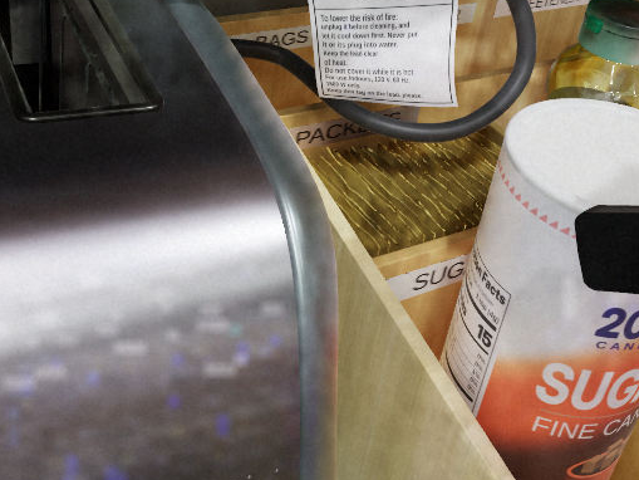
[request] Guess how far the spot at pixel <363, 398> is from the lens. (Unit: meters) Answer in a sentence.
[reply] It's 0.366 metres away.
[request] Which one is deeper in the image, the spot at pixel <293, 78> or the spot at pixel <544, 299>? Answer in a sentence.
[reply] My answer is the spot at pixel <293, 78>.
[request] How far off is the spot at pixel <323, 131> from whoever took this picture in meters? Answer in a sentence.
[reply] It's about 0.405 metres away.
